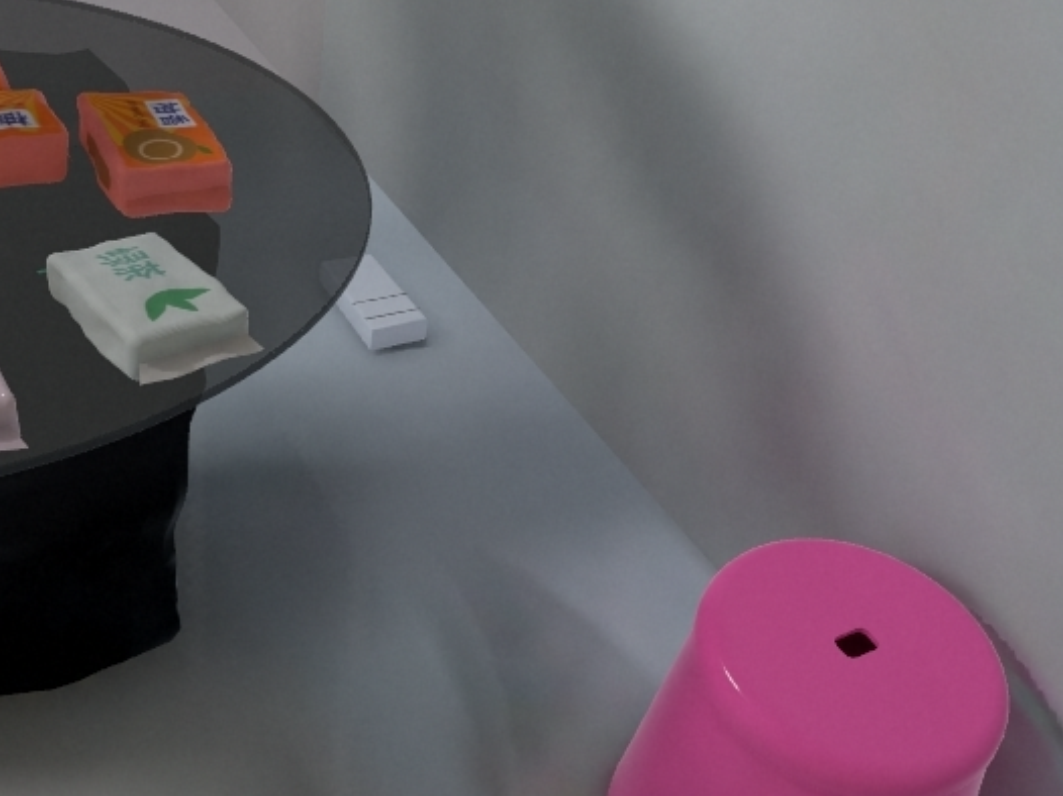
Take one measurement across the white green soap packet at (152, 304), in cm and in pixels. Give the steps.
Real size ≈ 6.8 cm
Endpoints: (103, 355), (193, 264)
Size in the image = √((193 - 103)² + (355 - 264)²) = 128 px
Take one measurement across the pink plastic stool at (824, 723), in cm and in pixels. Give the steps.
Real size ≈ 25.2 cm
Endpoints: (640, 723), (1007, 723)
Size in the image = 1007 - 640 = 367 px
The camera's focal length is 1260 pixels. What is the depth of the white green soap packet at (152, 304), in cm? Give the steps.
Depth = focal length · real size / size in the image = 1260 · 6.8 / 128 = 66.9 cm
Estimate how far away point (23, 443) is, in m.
0.55
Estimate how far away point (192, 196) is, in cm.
74.0
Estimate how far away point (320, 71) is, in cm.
179.8
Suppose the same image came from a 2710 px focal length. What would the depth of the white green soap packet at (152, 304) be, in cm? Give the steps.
Depth = focal length · real size / size in the image = 2710 · 6.8 / 128 = 144.0 cm
